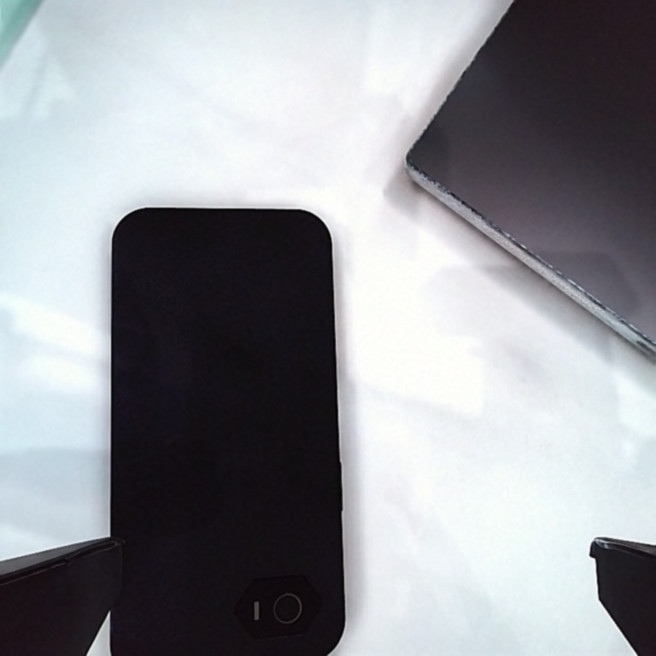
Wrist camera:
What's the range from the camera to the point at <243, 220>? 155 millimetres.
I'd like the distance from the camera to the point at <366, 59>. 178 millimetres.
The point at <604, 521> to the point at <243, 220>, how far? 192 millimetres.
Looking at this photo, what's the depth of the point at <604, 521>? 175 millimetres.
